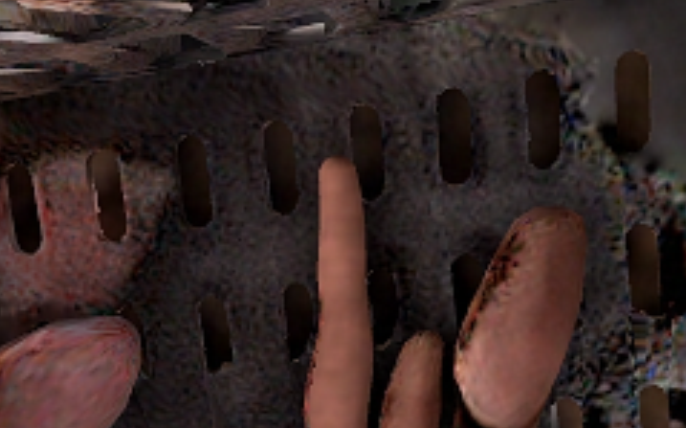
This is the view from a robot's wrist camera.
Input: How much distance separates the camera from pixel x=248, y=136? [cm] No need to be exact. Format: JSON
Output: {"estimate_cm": 22}
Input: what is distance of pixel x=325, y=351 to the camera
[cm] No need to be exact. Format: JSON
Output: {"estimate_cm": 21}
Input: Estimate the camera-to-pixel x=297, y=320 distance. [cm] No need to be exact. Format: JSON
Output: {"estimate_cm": 23}
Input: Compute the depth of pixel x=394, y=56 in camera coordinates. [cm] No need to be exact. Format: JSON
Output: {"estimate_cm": 21}
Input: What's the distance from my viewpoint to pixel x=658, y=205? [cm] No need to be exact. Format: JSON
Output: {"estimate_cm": 21}
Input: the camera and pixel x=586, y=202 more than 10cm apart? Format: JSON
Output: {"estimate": true}
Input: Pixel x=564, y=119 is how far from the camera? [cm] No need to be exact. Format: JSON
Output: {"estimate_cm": 21}
